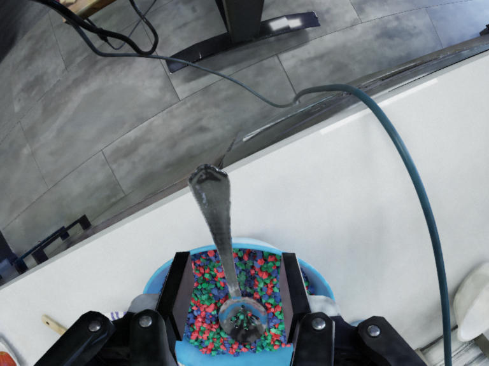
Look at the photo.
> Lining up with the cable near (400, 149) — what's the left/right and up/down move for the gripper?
Go 5.3 inches right and 1.5 inches up.
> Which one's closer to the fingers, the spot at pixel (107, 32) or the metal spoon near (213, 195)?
It's the metal spoon.
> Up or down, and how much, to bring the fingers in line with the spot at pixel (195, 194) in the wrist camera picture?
A correction of 0.7 inches up.
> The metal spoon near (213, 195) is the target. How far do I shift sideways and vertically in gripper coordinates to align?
Shift 0.5 inches left and 0.7 inches up.
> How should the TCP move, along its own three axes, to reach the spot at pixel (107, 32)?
It's 9.2 inches left, 7.5 inches up and 12.6 inches forward.
